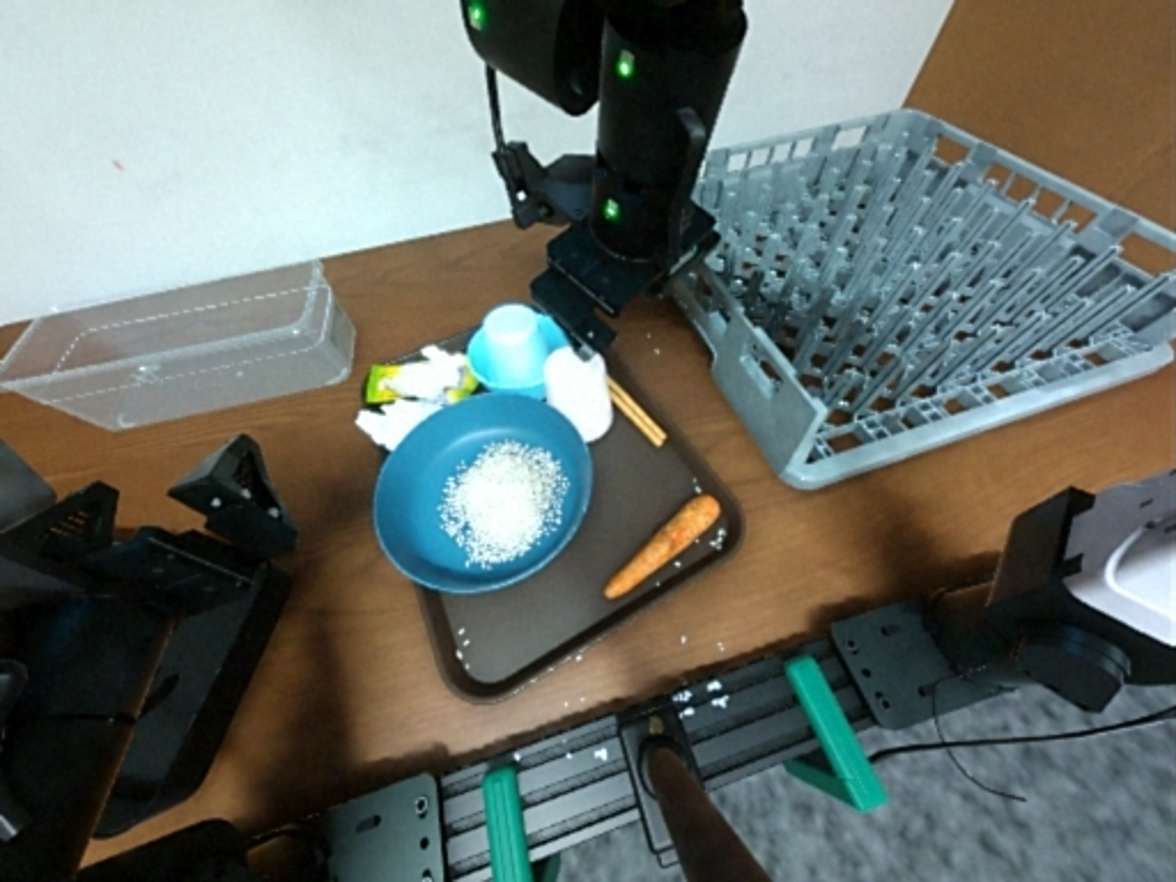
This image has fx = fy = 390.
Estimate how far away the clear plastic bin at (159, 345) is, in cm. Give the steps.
Real size ~ 15.8 cm
Edges: (162, 285), (188, 415)
Apparent size = sqrt((188 - 162)**2 + (415 - 285)**2) = 133 px
Depth = focal length * real size / apparent size = 390 * 15.8 / 133 = 46.3 cm
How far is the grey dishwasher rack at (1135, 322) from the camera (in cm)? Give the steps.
Real size ~ 51.5 cm
Edges: (702, 340), (1107, 201)
Apparent size = sqrt((1107 - 702)**2 + (340 - 201)**2) = 428 px
Depth = focal length * real size / apparent size = 390 * 51.5 / 428 = 46.9 cm
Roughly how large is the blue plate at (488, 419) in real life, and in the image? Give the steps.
Real size ~ 20.4 cm
Edges: (403, 571), (562, 412)
Apparent size = sqrt((562 - 403)**2 + (571 - 412)**2) = 225 px
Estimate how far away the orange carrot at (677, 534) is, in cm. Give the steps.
Real size ~ 12.3 cm
Edges: (618, 594), (714, 498)
Apparent size = sqrt((714 - 618)**2 + (594 - 498)**2) = 136 px
Depth = focal length * real size / apparent size = 390 * 12.3 / 136 = 35.3 cm
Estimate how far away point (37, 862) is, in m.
0.133
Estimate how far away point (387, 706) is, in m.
0.312
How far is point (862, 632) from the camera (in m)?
0.295
